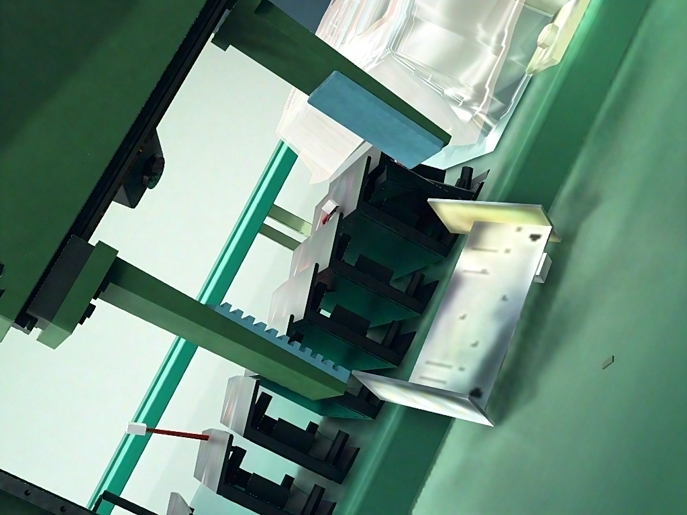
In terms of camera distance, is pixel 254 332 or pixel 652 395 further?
pixel 254 332

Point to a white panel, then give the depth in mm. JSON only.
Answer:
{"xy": [456, 351], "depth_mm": 281}

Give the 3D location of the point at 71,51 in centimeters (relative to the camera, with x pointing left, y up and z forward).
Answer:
(7.5, 5.7, 24.2)

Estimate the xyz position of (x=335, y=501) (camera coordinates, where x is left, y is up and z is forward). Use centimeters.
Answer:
(0.3, -8.7, 31.3)

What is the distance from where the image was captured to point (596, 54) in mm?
330

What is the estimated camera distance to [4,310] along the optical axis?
22.0 centimetres

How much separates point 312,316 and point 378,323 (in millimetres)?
68

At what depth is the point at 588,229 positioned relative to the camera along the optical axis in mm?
280

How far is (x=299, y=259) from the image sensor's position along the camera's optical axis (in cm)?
39.0

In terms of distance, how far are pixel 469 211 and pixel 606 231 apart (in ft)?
0.171

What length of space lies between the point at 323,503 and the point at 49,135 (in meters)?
0.167

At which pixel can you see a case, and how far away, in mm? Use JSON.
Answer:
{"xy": [210, 459], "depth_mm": 340}

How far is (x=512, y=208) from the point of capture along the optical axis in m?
0.289

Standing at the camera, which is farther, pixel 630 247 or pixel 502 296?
pixel 502 296

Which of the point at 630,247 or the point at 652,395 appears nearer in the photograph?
the point at 652,395

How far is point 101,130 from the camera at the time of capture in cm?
24.1

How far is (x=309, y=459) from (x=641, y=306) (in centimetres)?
13.9

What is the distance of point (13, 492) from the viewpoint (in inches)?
35.68

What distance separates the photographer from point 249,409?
31.1 cm
